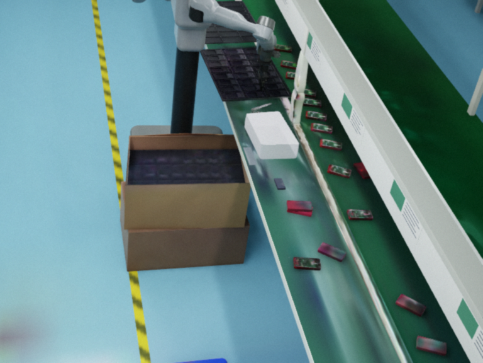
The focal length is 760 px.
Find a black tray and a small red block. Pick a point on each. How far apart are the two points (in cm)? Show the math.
Black tray: at (222, 50), depth ~ 470.5 cm
Small red block: at (410, 307), depth ~ 318.4 cm
Gap across the image ~ 157.2 cm
Depth gap = 470.5 - 318.4 = 152.1 cm
Straight-line distance = sqrt(gap across the image**2 + depth gap**2) = sqrt(157.2**2 + 152.1**2) = 218.7 cm
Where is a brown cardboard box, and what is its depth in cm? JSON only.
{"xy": [221, 203], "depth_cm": 399.2}
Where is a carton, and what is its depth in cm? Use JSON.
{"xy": [198, 246], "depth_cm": 416.0}
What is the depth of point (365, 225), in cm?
358.5
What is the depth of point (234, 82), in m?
4.410
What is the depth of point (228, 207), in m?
4.020
